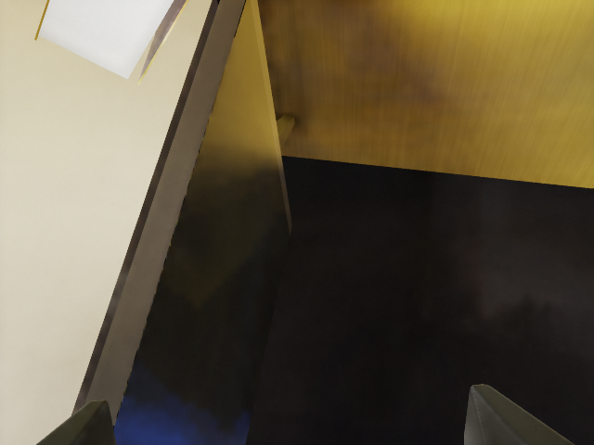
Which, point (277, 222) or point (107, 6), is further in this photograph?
point (277, 222)

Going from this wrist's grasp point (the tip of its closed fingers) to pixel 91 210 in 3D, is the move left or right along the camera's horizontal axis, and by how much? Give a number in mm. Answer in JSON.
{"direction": "left", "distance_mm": 101}

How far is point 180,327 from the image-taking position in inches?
13.38

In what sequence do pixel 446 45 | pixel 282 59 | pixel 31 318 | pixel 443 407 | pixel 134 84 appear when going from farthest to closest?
1. pixel 443 407
2. pixel 282 59
3. pixel 446 45
4. pixel 134 84
5. pixel 31 318

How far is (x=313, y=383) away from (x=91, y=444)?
0.667 m

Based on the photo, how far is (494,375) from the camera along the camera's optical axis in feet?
2.272

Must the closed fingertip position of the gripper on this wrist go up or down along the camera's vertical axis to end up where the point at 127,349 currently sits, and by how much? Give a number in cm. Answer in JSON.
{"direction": "down", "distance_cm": 2.1}

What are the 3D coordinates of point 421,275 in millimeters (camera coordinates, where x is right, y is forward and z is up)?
(150, 771, -64)

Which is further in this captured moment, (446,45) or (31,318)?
(446,45)

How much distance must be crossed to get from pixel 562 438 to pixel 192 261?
10.82 inches

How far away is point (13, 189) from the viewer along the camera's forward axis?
33.0 cm

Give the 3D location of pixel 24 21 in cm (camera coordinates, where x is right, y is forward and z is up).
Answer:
(-16.5, 39.0, 12.2)

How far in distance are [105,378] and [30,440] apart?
0.038 metres

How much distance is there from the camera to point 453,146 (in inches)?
27.69

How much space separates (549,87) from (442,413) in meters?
0.362

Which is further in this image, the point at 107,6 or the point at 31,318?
the point at 31,318

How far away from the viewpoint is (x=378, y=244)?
0.802 metres

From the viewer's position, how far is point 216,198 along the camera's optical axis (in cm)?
37.8

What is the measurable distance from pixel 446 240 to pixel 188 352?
48.8 centimetres

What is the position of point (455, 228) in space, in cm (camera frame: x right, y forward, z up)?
(19.4, 78.6, -0.7)

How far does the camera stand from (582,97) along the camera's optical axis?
604mm

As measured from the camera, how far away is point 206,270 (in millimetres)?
375

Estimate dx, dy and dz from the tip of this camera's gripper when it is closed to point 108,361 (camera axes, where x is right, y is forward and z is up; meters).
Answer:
(-0.082, 0.168, -0.026)

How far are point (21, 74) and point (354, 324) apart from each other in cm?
50.8

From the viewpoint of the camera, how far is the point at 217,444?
18.08 inches

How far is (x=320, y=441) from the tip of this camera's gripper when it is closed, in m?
0.646

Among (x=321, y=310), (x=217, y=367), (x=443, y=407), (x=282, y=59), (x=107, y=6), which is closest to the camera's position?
(x=107, y=6)
